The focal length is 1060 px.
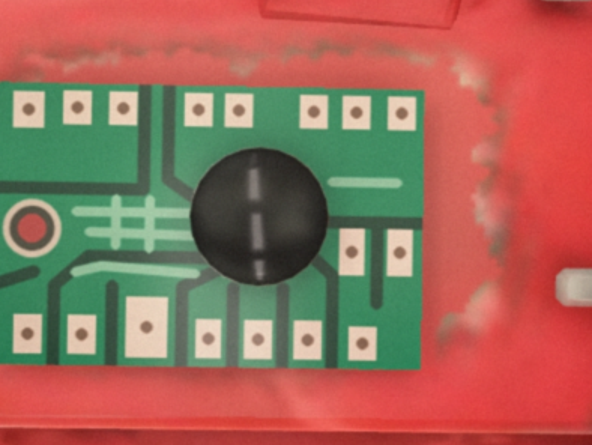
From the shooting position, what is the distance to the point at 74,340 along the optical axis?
0.078 meters

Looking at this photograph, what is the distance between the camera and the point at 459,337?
8.2cm

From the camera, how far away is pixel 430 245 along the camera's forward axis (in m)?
0.082

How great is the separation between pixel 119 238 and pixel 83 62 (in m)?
0.014

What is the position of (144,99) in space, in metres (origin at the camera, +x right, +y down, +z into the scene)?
(-0.011, -0.009, 0.079)

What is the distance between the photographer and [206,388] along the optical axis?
0.081m

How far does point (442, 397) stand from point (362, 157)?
0.019m

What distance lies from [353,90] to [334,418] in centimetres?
2.5

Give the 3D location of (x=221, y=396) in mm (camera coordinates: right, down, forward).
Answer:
(-6, 13, 81)

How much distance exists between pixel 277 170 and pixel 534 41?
0.023 m

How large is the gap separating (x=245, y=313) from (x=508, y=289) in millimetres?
20

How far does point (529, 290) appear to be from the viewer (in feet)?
0.271

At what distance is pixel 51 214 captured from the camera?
7.8cm

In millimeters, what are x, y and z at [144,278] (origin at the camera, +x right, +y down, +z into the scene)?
(-11, 4, 79)

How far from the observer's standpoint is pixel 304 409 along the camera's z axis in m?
0.081

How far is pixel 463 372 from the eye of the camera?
3.24 inches

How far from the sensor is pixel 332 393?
8.1cm
